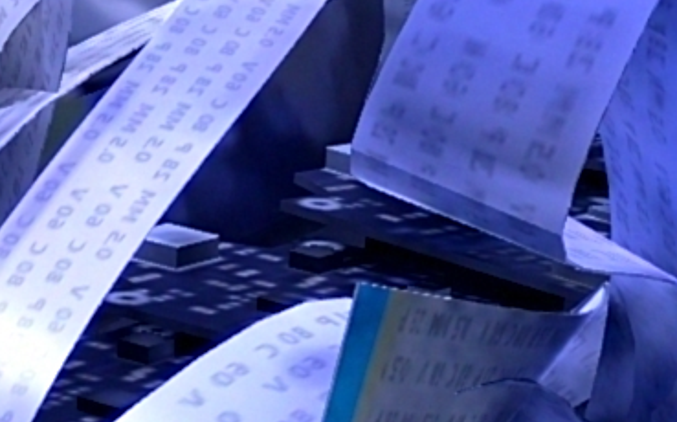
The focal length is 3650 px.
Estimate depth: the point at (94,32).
648 mm
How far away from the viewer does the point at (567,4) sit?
233 mm
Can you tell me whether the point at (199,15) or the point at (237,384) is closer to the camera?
the point at (237,384)
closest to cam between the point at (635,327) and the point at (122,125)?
the point at (635,327)
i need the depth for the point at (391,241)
412 mm
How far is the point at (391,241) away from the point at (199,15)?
51 mm
